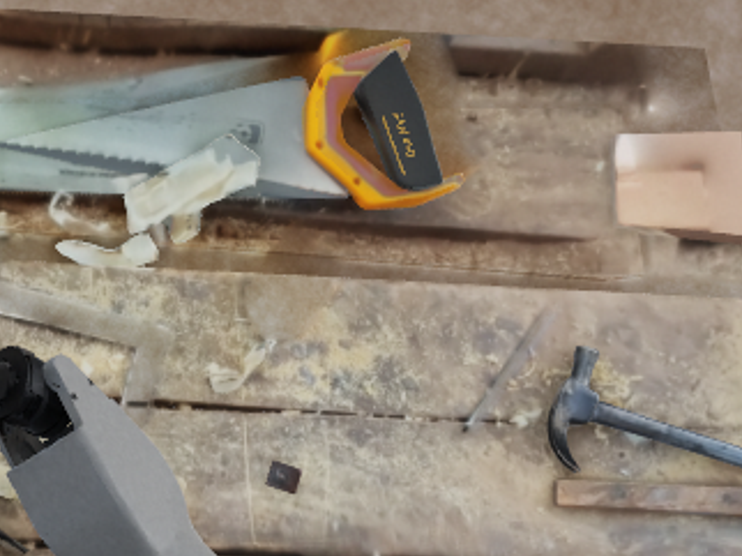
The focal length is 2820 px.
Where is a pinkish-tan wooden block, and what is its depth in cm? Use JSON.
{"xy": [655, 197], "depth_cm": 272.2}
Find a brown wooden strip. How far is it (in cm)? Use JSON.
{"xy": [593, 497], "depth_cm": 264.4}
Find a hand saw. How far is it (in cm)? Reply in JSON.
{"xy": [273, 130], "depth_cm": 272.0}
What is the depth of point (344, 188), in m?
2.709
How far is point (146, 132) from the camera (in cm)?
272.0
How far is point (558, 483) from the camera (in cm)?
264.5
